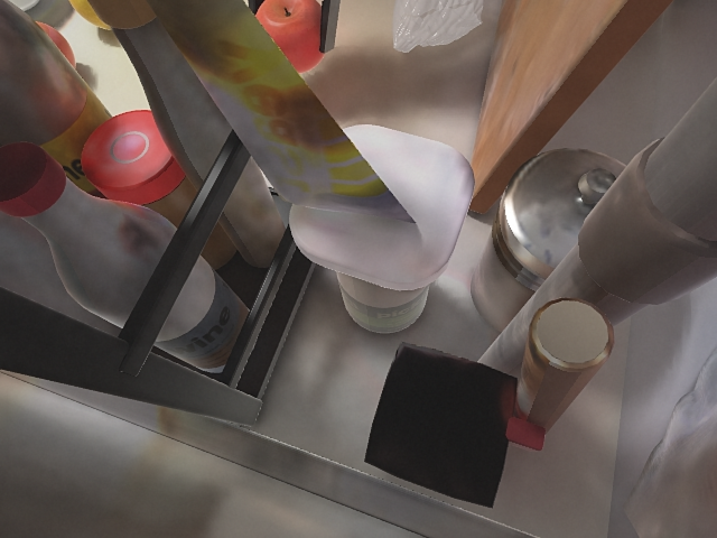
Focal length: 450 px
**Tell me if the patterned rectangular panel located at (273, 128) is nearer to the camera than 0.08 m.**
nope

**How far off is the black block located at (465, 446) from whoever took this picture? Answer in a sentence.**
Its depth is about 0.224 m.

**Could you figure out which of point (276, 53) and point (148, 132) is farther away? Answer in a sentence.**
Point (148, 132) is the farther one.

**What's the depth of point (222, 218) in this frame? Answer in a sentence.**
It's 0.325 m away.

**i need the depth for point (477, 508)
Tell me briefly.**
Maybe 0.335 m.

